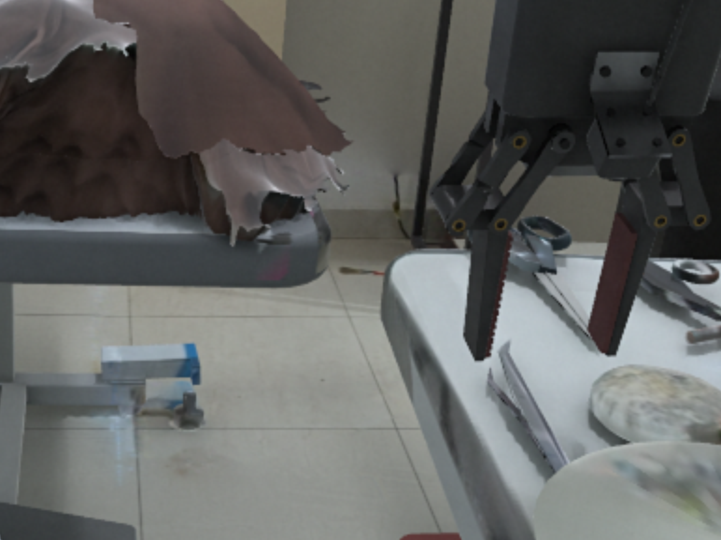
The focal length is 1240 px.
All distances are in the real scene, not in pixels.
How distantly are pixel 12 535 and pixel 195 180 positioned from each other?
923 mm

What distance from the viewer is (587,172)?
563mm

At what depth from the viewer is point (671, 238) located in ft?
4.361

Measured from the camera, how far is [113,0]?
2.897 ft

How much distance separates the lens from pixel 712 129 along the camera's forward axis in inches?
50.42

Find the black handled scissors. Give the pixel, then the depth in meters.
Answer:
(537,260), 0.828 meters

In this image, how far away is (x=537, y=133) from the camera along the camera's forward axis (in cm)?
54.7

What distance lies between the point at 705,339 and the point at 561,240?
146mm

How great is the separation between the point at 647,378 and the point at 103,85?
41.7 centimetres

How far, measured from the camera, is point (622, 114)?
522 mm

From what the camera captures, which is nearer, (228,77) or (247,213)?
(247,213)

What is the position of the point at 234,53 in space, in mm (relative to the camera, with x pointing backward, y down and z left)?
(-928, -161, 94)

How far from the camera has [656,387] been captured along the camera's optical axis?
2.158 feet

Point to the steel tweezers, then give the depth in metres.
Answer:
(529,413), 0.628 metres

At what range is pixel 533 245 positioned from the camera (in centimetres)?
85.6

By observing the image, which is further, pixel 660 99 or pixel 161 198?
pixel 161 198

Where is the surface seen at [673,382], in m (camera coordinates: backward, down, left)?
(-0.666, 0.060, -0.167)

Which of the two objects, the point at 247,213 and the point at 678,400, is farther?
the point at 247,213

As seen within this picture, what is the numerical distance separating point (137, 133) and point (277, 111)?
4.99 inches

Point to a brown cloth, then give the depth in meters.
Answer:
[197,71], 0.875 meters
